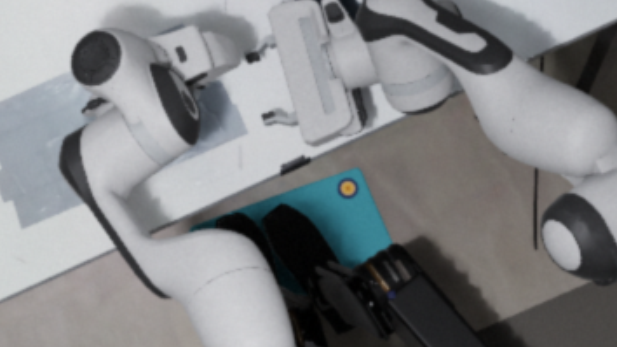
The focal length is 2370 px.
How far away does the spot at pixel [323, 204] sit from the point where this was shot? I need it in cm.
409 cm

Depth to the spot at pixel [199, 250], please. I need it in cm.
273 cm

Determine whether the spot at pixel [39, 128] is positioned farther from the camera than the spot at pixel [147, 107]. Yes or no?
Yes

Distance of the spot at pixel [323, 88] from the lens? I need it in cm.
321 cm

